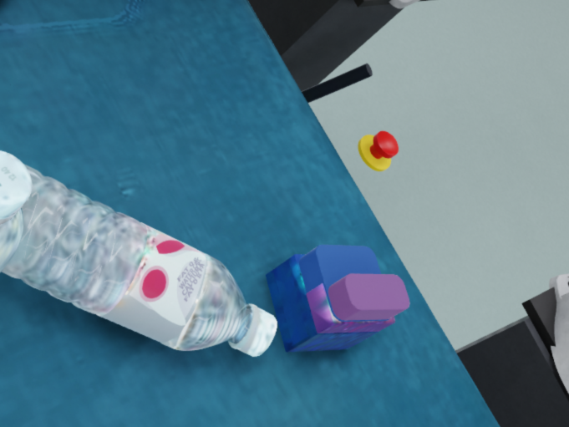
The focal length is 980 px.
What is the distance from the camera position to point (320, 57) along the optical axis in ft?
3.677

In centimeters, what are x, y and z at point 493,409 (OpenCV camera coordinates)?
(20.3, 19.1, 95.8)

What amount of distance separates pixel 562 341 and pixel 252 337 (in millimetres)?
378

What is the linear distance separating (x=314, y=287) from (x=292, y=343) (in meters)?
0.046

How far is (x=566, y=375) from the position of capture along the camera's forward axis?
0.897 metres

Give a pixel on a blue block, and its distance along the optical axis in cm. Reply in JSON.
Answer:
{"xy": [296, 277], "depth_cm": 71.5}

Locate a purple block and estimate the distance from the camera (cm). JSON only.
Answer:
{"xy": [364, 292], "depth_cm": 68.5}

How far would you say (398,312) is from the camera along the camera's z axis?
0.705 metres

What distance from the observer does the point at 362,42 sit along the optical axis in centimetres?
114.4

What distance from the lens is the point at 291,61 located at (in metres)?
1.085

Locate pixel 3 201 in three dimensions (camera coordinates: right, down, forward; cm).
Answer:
(-12.4, -0.5, 42.9)

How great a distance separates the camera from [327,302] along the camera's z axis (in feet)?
2.261

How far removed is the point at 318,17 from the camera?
100.8cm

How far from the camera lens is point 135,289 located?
0.594 metres

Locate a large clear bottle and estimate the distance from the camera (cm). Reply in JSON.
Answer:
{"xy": [171, 299], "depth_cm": 60.5}

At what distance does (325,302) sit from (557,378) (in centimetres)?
32.2
